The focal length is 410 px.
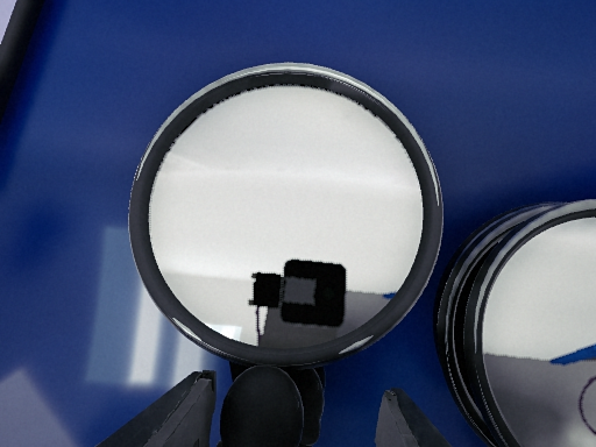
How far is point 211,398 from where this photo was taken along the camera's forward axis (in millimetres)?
91

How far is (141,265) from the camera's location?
0.100 meters

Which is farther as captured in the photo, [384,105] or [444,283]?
[444,283]

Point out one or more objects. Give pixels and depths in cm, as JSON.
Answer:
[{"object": "round mirror", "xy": [254, 236], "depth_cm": 10.2}]

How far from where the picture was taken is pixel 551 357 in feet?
0.335

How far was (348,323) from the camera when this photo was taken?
98 mm

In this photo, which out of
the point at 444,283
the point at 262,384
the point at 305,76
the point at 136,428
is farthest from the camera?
the point at 444,283

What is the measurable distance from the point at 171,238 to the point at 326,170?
4.3 centimetres

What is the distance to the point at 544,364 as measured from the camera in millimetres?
102

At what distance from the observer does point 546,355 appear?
0.336 feet

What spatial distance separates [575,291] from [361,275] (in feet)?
0.186

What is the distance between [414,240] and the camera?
0.103 metres

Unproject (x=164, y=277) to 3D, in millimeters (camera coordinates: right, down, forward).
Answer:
(-33, 14, 102)

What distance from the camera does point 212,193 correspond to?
4.15 inches

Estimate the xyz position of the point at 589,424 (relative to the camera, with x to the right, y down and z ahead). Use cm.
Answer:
(7.0, 4.8, 9.8)

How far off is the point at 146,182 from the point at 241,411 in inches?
2.40

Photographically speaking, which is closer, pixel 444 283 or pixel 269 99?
pixel 269 99

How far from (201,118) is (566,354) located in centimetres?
11.3
